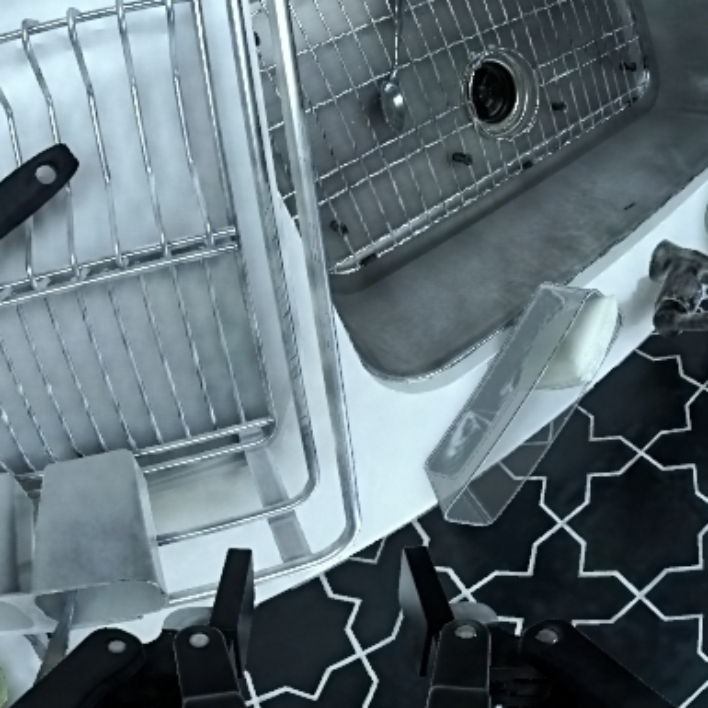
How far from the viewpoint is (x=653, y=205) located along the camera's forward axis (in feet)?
1.630

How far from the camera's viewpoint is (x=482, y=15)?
0.535 m

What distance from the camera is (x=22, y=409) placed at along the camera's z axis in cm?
29.2

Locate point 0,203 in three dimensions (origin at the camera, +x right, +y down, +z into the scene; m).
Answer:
(-0.170, -0.066, 0.192)

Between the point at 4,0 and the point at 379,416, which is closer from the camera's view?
the point at 4,0

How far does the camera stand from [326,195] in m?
0.536

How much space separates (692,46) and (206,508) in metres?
0.897

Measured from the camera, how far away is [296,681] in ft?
1.295

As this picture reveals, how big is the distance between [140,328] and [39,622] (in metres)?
0.196

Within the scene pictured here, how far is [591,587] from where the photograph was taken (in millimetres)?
368

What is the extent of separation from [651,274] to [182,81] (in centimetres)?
50.4

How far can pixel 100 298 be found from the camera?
28.3cm

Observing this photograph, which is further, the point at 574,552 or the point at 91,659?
the point at 574,552

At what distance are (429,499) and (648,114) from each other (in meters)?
0.685

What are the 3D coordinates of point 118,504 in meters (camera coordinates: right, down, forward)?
(-0.128, 0.089, 0.254)

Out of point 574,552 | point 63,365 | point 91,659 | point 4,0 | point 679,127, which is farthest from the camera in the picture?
point 679,127

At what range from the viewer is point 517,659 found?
3.96 inches
